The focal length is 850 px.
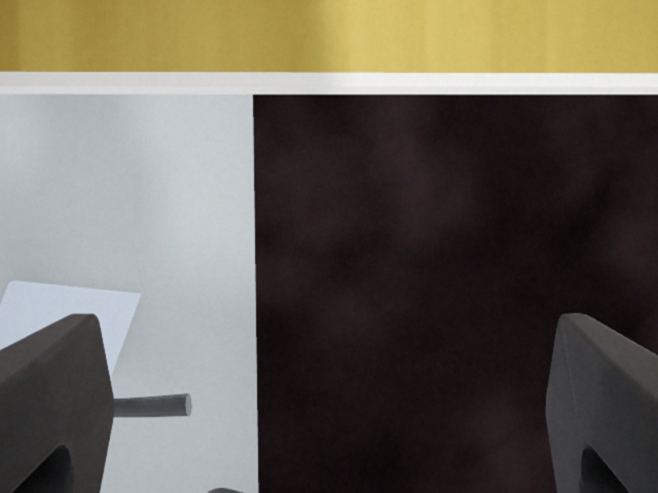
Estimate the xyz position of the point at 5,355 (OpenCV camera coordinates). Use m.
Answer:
(-0.029, 0.010, 0.077)

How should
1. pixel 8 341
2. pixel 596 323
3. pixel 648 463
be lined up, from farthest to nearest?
pixel 8 341 > pixel 596 323 > pixel 648 463

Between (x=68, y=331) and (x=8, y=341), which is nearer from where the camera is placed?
(x=68, y=331)

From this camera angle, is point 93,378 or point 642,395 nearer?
point 642,395

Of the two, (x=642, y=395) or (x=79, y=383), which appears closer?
(x=642, y=395)

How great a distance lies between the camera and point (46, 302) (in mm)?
894

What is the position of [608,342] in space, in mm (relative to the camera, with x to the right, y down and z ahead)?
(26, 9, 79)

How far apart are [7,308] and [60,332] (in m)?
0.867

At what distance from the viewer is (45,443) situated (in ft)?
0.255

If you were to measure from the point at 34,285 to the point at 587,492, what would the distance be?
2.872 ft

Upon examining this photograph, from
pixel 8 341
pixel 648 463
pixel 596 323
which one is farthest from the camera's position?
pixel 8 341

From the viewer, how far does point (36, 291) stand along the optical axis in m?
0.893

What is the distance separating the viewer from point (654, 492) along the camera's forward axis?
64 millimetres

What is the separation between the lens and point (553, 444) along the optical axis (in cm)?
9.4

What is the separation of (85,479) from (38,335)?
0.055ft

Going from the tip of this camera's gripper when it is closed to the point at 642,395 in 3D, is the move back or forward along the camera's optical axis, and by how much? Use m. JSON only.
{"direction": "back", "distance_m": 0.030}

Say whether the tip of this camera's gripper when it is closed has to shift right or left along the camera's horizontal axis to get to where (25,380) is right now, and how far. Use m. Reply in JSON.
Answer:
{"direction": "left", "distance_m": 0.026}

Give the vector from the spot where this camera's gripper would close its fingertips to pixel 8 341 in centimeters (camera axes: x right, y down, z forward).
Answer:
(-33.3, 8.6, 79.8)

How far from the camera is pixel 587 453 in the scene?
82mm

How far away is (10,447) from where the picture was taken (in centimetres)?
7.1

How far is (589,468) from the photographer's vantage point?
0.083 m

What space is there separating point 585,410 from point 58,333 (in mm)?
52

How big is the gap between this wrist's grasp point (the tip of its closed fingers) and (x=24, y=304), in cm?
85.9

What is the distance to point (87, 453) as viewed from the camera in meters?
0.089

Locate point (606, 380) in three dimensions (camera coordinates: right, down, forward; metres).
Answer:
(0.025, 0.012, 0.074)
